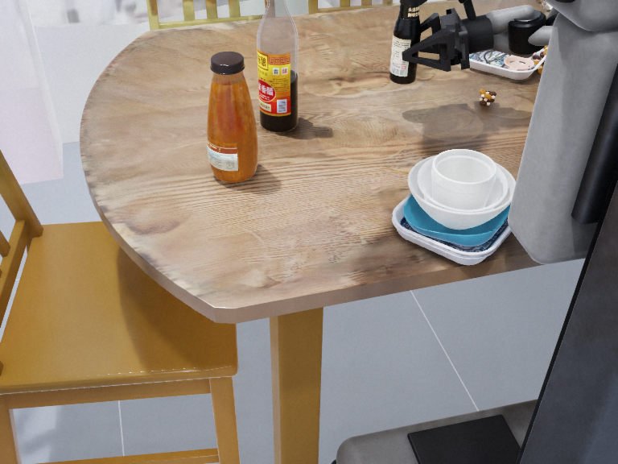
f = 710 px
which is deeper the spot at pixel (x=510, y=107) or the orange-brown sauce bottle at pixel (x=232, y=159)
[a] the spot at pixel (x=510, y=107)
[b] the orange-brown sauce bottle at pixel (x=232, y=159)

a

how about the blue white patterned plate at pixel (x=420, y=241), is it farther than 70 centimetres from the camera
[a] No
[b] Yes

b

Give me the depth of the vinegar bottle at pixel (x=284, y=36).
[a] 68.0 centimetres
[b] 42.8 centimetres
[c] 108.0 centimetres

c

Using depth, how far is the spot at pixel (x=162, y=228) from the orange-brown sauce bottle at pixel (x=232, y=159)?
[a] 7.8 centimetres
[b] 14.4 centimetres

b

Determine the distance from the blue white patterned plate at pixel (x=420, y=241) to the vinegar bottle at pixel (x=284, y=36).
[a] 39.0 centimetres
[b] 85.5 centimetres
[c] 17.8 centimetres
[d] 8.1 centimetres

a

